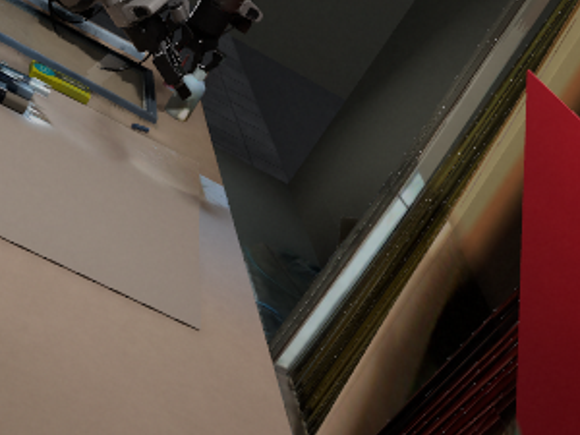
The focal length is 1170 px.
- lens-to-thin beige board seen at (12, 161) distance: 1.64 m
- more distant: the spot at (47, 173) or the spot at (209, 16): The spot at (209, 16)
- deeper of the spot at (153, 105) and the spot at (145, 302): The spot at (153, 105)
- d(the thin beige board seen at (12, 161), the spot at (246, 8)): 0.83 m
- camera-to-spot at (22, 51) distance: 2.03 m
- the spot at (134, 28)–the spot at (153, 105) distance: 0.15 m
- the spot at (134, 28) distance from lens: 2.14 m
